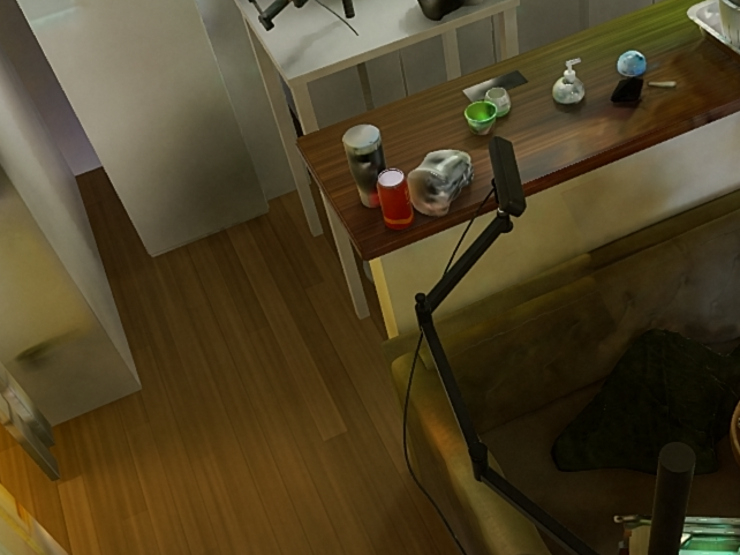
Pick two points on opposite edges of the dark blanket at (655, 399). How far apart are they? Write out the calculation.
True size ≈ 37.7 cm
Opposite edges: (653, 474), (658, 327)
Size in pixels = √((658 - 653)² + (474 - 327)²) = 147 px
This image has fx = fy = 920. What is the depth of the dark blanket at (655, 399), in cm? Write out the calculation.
Distance = focal length · true size / size in pixels = 920 · 37.7 / 147 = 235.9 cm
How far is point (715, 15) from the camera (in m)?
2.280
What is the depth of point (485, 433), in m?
2.379
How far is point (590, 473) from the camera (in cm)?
226.5
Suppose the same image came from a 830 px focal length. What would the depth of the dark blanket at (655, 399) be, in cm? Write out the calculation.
Distance = focal length · true size / size in pixels = 830 · 37.7 / 147 = 212.9 cm
